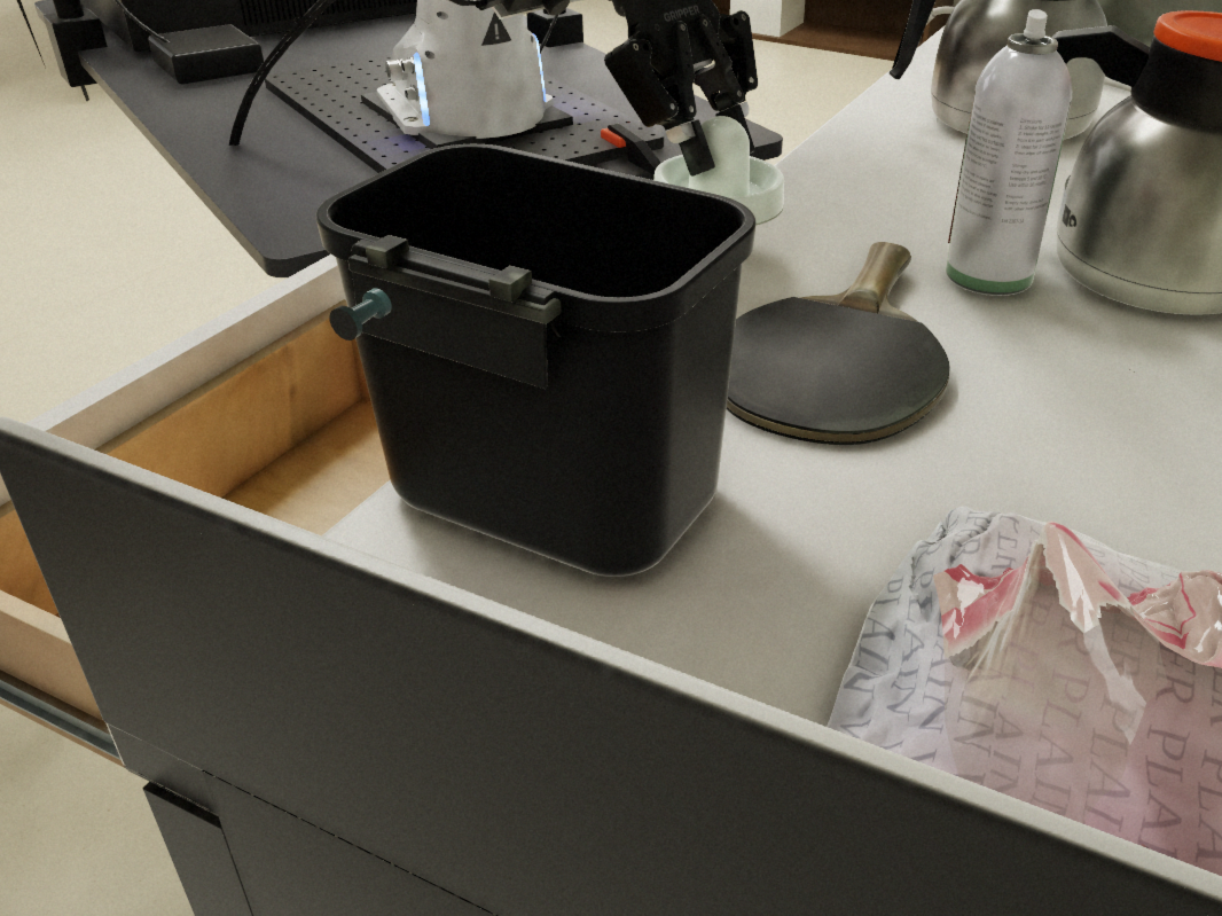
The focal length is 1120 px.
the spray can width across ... 6.5cm.
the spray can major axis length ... 19.6cm.
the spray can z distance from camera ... 80.5cm.
